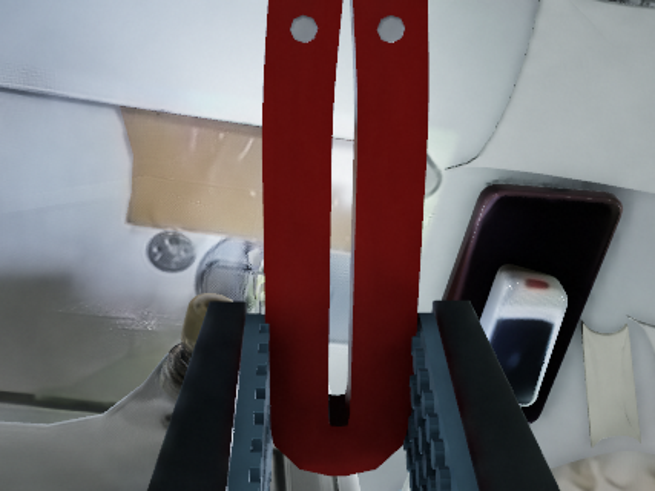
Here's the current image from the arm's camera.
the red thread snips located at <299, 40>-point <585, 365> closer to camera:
red thread snips located at <299, 40>
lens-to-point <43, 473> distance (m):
0.27
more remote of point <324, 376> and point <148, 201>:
point <148, 201>
